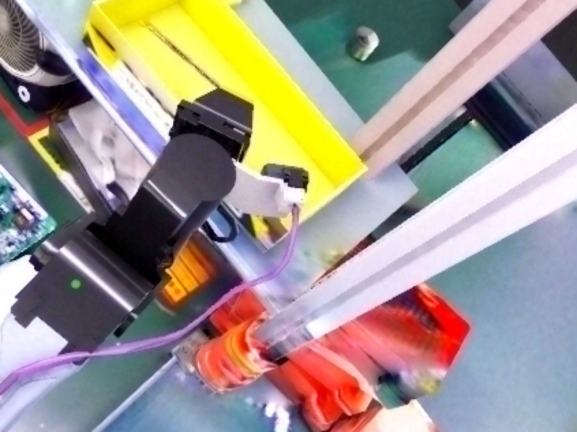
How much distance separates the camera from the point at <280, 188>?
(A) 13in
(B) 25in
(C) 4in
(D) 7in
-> (B)
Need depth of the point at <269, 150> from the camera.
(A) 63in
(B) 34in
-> (B)
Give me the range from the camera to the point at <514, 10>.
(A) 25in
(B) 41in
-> (A)
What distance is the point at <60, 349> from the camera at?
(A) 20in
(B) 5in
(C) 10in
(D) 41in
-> (A)
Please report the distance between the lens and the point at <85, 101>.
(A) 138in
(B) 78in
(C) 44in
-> (C)
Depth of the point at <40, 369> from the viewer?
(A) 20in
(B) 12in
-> (A)
